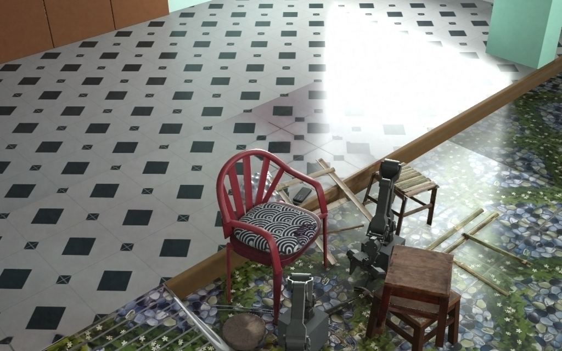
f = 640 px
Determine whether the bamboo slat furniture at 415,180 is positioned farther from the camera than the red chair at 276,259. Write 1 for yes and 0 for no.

1

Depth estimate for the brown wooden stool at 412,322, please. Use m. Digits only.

2.33

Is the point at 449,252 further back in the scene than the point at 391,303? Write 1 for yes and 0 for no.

1

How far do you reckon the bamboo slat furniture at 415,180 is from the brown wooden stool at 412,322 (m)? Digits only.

0.91

